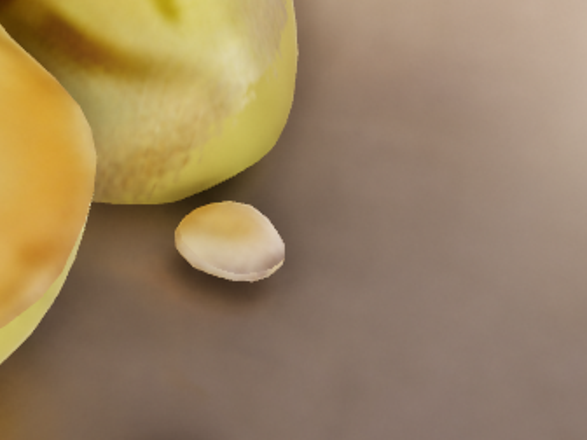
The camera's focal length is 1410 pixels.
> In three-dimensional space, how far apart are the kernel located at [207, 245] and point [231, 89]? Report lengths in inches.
0.8
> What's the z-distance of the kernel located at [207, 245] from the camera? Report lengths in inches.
6.6
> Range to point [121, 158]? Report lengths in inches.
6.8
